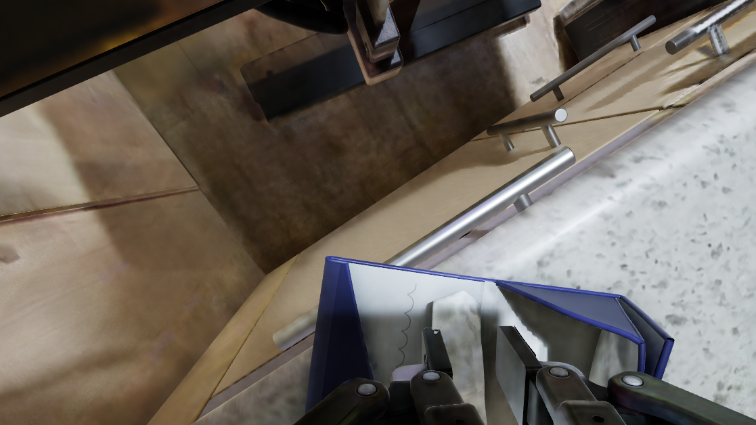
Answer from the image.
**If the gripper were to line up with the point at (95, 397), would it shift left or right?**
left

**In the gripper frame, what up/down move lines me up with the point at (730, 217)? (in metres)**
0.048 up

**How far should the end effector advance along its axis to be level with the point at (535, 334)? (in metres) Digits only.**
0.014

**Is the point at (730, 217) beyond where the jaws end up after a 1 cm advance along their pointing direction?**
yes

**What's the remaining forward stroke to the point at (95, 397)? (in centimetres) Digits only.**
17.5

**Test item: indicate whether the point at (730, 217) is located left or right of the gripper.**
right

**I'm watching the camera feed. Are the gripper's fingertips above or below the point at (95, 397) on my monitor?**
above

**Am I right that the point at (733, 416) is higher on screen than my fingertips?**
no

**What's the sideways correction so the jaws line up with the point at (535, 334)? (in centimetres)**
3.2 to the right

